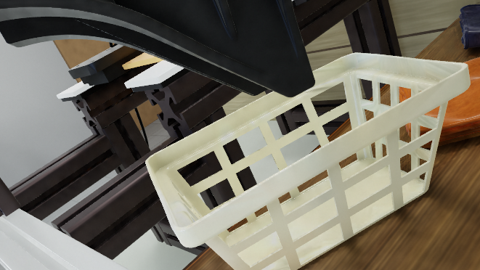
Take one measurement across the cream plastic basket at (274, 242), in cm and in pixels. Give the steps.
Actual size ~ 14.4 cm
Edge pixels: (177, 238), (470, 83)
Size in the image = sqrt((470 - 177)**2 + (238 - 83)**2) = 331 px
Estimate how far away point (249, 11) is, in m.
0.15
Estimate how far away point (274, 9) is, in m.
0.16
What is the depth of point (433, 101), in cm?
18.9
